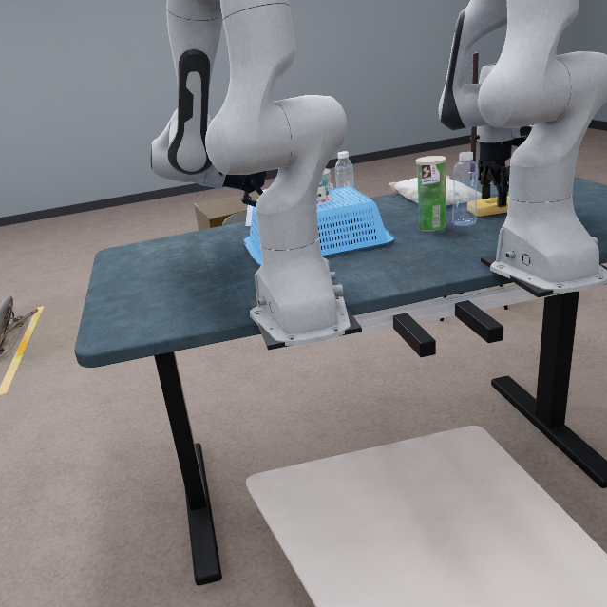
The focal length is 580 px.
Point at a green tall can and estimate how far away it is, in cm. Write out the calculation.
Position in the image: (433, 180)
Opposite edges: (431, 165), (432, 233)
Span in the image = √((432 - 431)² + (233 - 165)²) = 68 px
Actual span ≈ 16.7 cm
Distance = focal length × actual span / span in the image = 580 × 16.7 / 68 = 142.4 cm
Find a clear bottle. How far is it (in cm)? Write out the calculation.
Position in the image: (464, 217)
Opposite edges: (464, 226), (466, 160)
Span in the image = √((466 - 464)² + (226 - 160)²) = 66 px
Actual span ≈ 15.7 cm
Distance = focal length × actual span / span in the image = 580 × 15.7 / 66 = 138.0 cm
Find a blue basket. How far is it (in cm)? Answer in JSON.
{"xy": [353, 199], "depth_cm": 145.1}
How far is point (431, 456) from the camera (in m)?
1.54
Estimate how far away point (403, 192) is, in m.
1.75
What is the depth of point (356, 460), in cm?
156.8
